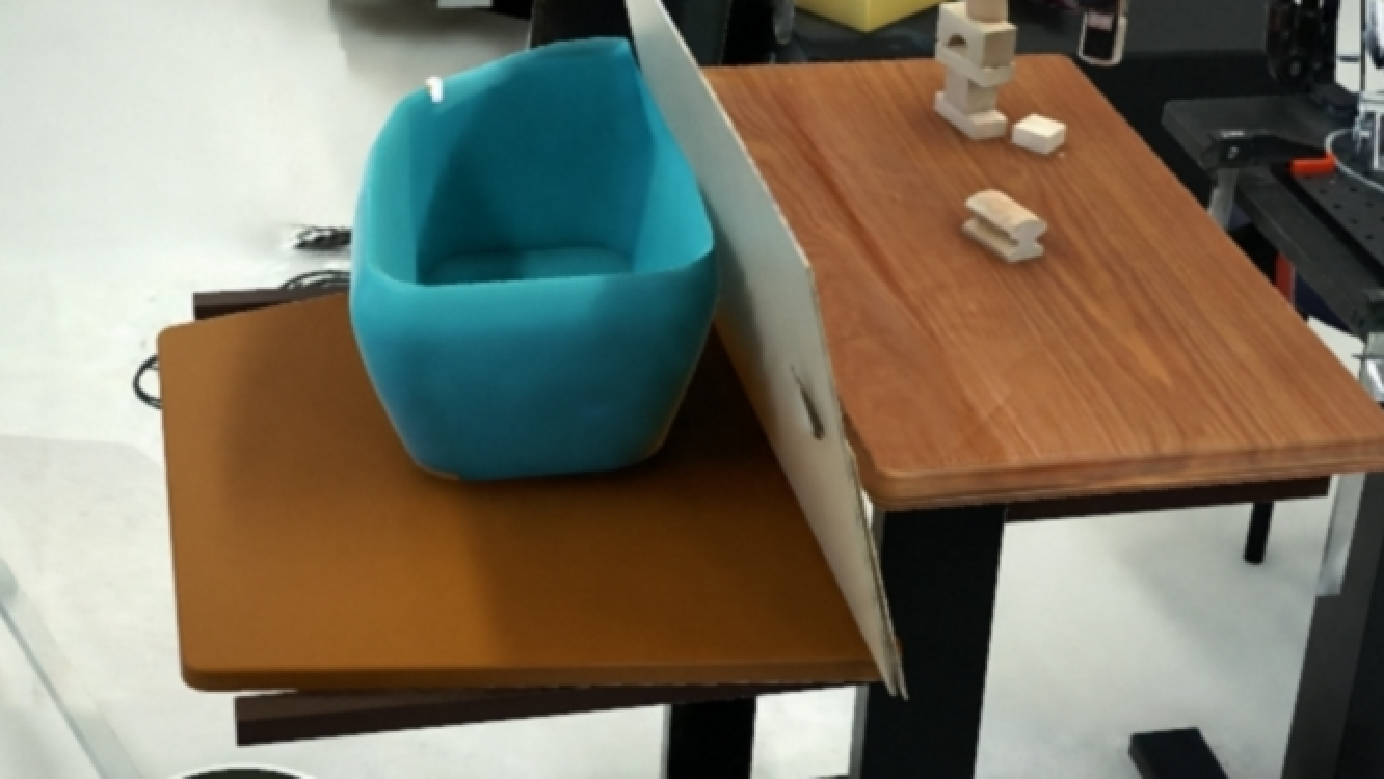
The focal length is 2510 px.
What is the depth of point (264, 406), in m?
1.756
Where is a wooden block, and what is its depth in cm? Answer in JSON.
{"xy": [1019, 237], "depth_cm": 170.5}
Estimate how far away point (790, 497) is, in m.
1.690
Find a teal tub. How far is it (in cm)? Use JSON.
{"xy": [497, 266], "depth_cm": 195.8}
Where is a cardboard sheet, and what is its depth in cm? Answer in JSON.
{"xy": [769, 266], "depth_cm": 149.6}
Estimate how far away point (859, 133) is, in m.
1.888
